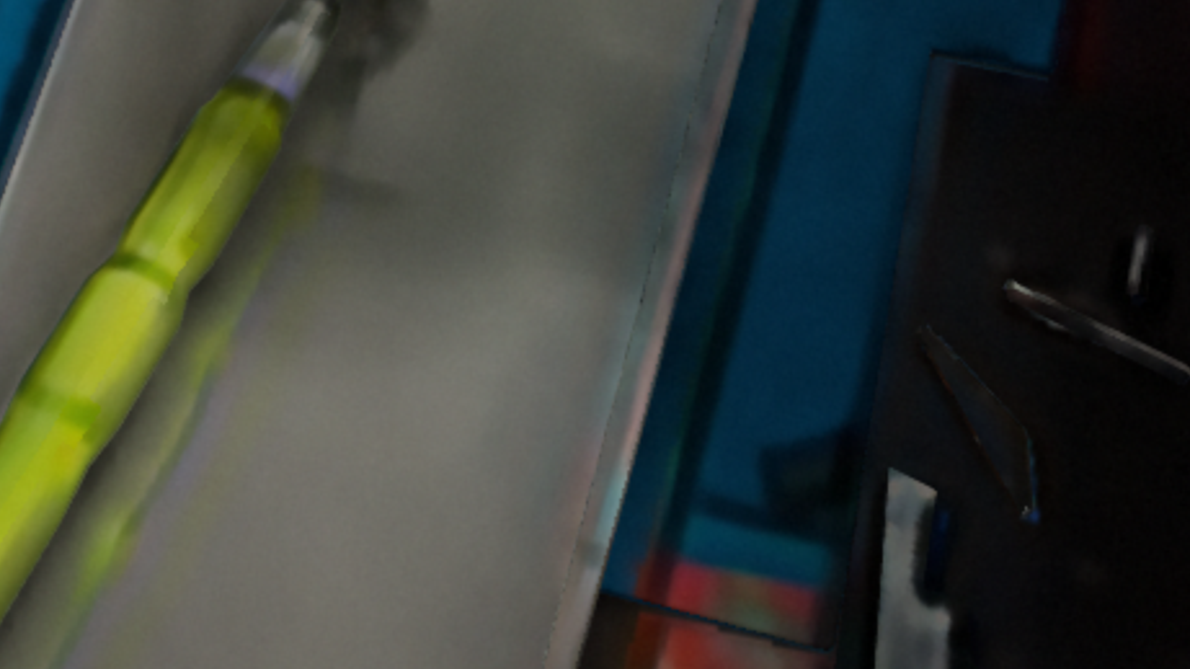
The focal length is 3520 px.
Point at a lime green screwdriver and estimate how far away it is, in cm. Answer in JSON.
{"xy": [68, 391], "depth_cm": 34.8}
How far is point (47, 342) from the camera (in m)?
0.35
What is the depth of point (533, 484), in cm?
36.3
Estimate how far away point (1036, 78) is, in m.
0.40
